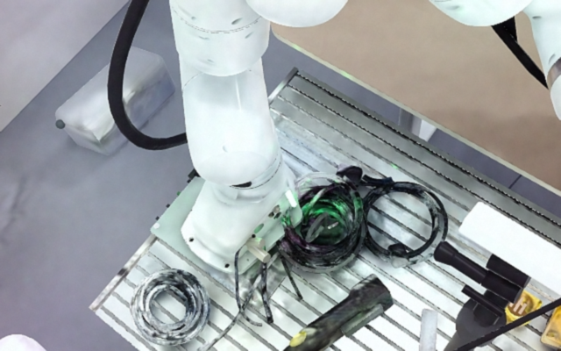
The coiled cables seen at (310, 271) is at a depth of 110.9 centimeters.
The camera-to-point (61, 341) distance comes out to 191.9 centimeters.
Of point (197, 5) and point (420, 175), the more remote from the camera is point (420, 175).
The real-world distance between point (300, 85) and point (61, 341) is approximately 111.9 centimeters.
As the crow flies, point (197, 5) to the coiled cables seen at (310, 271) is 57.3 centimeters.
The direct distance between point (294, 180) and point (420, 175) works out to 22.8 centimeters.
